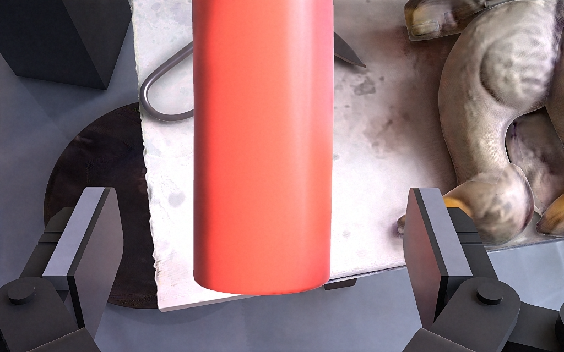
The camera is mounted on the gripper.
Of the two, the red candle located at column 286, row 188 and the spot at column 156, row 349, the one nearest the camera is the red candle located at column 286, row 188.
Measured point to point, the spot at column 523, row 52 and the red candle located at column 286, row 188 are 21 centimetres apart.
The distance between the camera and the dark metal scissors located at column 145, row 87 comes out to 37 centimetres.
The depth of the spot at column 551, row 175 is 35 centimetres.
